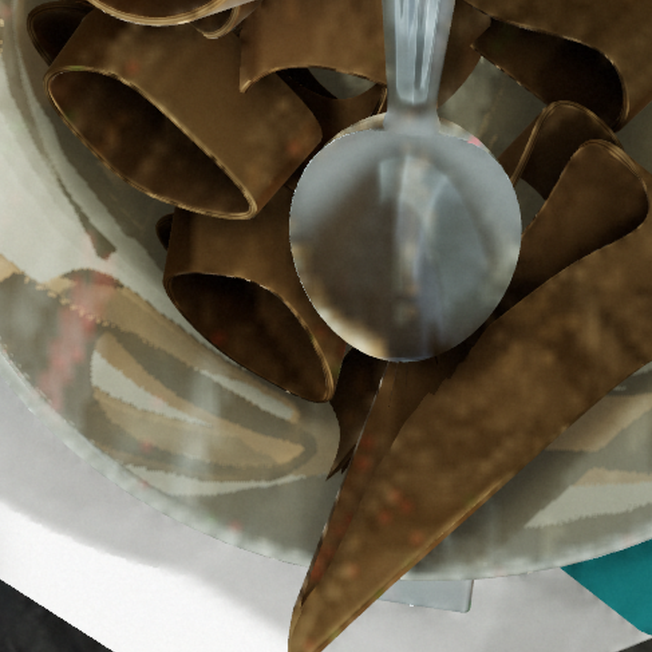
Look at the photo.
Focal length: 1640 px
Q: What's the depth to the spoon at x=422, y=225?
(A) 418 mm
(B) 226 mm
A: B
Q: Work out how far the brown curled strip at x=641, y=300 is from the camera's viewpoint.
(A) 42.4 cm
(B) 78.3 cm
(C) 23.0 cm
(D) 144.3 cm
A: C
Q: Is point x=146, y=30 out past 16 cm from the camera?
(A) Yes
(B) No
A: A
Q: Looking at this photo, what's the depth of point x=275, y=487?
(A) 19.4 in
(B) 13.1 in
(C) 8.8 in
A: C
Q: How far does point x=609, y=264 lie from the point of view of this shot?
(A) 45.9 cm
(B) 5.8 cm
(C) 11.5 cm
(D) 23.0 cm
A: D
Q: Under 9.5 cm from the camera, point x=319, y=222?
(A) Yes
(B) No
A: B
